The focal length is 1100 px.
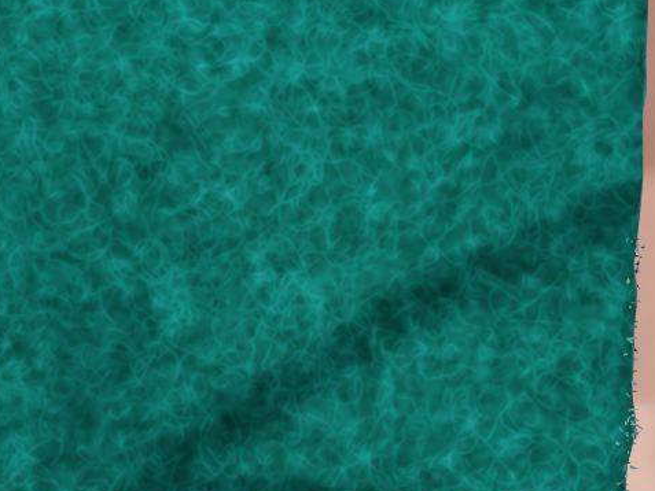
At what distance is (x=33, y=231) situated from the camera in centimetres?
9.0

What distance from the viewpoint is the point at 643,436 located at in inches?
8.66

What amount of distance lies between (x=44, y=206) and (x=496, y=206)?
0.120 feet

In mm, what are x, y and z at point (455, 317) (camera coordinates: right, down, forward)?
(10, 6, 90)

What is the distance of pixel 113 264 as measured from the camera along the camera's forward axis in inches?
3.57

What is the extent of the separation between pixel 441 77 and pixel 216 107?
0.018m

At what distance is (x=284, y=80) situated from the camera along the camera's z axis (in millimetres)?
89

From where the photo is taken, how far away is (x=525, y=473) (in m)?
0.090

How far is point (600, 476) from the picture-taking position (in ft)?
0.293

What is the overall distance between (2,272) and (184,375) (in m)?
0.017

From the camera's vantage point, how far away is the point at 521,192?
3.49 inches

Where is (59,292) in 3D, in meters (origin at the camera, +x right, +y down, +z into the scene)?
(-0.022, 0.004, 0.090)

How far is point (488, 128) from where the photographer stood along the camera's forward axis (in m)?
0.088

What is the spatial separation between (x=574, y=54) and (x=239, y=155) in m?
0.028

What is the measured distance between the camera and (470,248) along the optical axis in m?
0.089

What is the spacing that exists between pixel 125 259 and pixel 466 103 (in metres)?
0.031

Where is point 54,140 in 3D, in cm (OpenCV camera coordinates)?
(-2.2, -0.8, 8.9)
